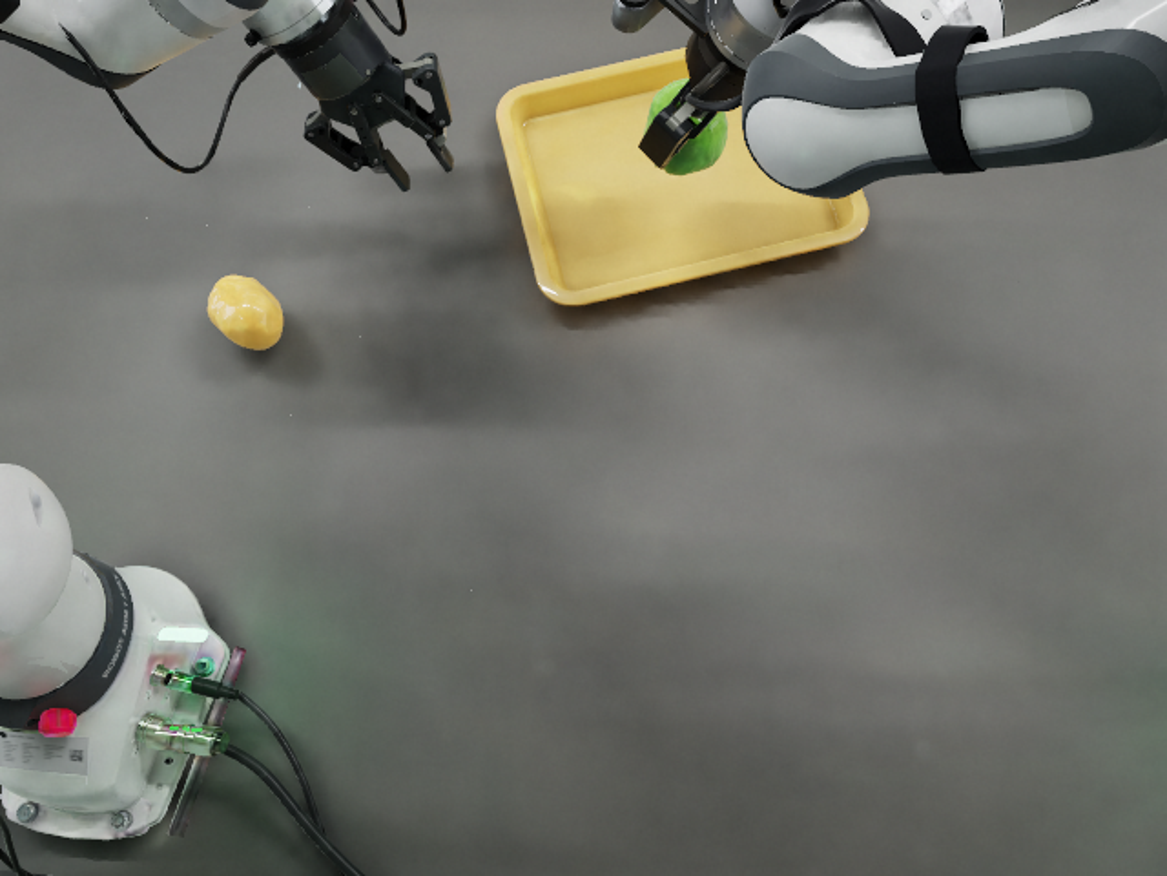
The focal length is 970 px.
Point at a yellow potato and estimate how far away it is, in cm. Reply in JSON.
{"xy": [245, 302], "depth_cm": 89.4}
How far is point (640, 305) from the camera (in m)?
0.961
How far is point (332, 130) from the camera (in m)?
0.888
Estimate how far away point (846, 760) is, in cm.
81.0
